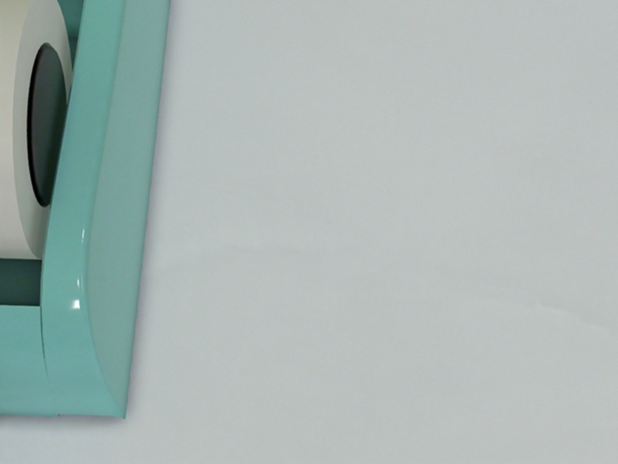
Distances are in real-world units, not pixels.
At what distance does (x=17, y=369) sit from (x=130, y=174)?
0.189 feet

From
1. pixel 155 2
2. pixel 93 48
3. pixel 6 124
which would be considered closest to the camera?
pixel 6 124

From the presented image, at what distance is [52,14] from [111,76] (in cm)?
2.1

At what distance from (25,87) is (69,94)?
31mm

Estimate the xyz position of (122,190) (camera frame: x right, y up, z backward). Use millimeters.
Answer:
(-46, 10, -296)

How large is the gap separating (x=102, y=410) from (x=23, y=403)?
18 millimetres

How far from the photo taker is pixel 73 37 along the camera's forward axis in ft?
1.09

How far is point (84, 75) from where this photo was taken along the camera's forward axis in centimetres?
29.2

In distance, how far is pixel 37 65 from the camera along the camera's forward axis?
26.7 centimetres

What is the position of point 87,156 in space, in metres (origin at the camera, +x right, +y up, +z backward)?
(-0.051, 0.017, -0.280)

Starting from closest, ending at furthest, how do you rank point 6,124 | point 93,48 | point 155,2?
point 6,124
point 93,48
point 155,2

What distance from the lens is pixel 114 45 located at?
29.8 centimetres

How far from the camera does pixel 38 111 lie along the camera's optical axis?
26.8 cm

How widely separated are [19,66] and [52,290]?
0.05 m

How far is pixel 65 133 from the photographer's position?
283mm

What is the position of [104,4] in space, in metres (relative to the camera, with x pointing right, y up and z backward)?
(-0.051, 0.057, -0.303)

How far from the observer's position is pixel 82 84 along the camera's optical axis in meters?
0.29

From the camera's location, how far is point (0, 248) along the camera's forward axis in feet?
0.88

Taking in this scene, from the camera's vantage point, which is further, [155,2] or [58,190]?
[155,2]

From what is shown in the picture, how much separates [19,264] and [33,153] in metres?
0.04

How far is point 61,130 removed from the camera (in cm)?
29.2

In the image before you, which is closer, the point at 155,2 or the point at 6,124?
the point at 6,124

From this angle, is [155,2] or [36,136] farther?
[155,2]
